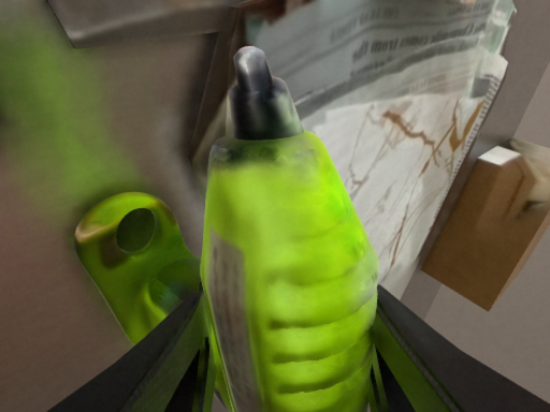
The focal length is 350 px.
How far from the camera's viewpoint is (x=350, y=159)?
0.267 meters

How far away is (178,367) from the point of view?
0.232 ft

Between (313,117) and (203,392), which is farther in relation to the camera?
(313,117)

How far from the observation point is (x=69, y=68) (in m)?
0.125

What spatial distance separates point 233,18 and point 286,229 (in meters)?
0.122

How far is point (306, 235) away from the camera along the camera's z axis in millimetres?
65

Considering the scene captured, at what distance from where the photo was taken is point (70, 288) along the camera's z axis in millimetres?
167

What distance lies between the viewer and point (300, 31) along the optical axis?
0.176 m

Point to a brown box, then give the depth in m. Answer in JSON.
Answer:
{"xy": [487, 253], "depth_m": 0.542}

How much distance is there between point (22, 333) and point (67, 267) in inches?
1.42

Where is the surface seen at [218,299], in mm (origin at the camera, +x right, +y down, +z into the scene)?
(-12, 19, 72)

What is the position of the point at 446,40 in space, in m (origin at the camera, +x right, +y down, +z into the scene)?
(0.143, -0.139, 0.295)

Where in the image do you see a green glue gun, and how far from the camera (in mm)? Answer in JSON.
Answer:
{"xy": [268, 299], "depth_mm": 66}

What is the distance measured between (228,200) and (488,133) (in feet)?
1.849

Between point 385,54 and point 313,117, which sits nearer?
point 313,117

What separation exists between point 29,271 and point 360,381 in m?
0.142

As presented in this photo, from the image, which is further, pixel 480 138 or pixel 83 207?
pixel 480 138

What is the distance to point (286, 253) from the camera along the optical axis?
6.5 cm

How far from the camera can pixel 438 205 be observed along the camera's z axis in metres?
0.466
